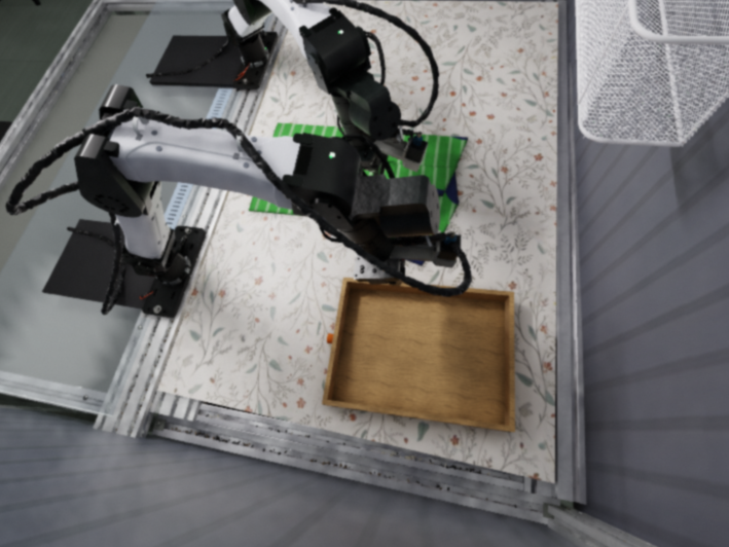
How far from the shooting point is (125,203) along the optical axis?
433mm

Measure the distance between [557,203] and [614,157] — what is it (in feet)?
0.518

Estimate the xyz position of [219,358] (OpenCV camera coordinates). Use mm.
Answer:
(-273, 160, 718)

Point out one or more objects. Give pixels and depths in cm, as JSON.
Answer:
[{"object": "box", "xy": [460, 385], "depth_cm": 64.7}]

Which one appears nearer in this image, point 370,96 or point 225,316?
point 370,96

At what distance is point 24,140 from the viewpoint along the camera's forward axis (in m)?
1.054

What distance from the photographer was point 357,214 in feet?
1.387

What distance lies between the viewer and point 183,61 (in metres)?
1.042

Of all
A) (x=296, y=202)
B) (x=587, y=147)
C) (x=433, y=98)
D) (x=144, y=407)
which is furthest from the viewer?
(x=587, y=147)

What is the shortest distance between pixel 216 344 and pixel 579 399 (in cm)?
64.7

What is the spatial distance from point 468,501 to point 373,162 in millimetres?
581

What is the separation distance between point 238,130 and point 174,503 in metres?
0.346

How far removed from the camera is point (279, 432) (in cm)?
66.2

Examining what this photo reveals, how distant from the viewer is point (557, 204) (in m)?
0.774

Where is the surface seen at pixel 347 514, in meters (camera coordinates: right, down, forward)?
(-0.019, 0.262, 0.416)

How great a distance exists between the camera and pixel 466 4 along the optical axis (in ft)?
3.330

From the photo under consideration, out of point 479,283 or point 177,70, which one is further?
point 177,70

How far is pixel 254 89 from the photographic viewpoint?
98.4cm
